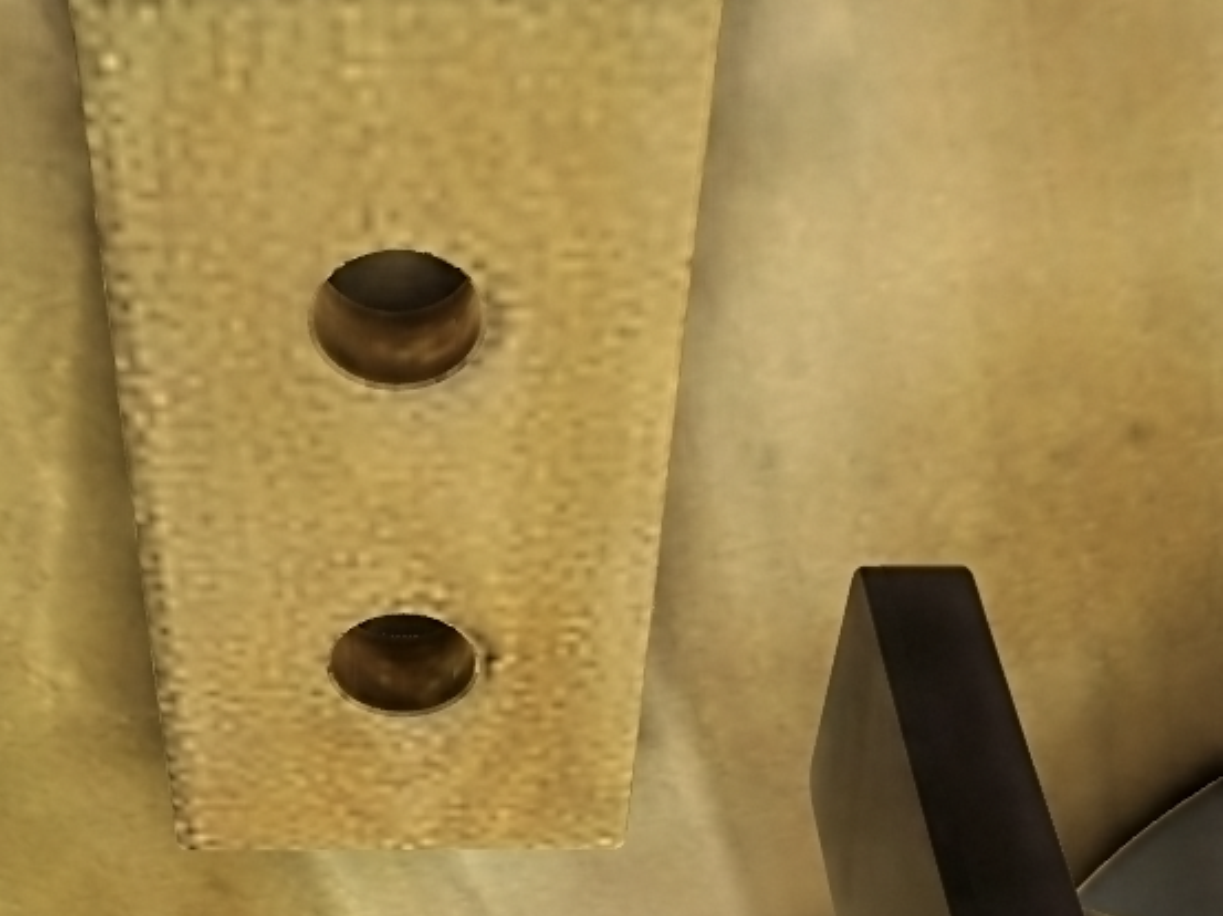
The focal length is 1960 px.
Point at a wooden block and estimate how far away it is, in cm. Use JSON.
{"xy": [596, 125], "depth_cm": 12.9}
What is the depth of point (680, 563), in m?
0.170
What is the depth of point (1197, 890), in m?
0.180
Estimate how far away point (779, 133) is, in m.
0.141
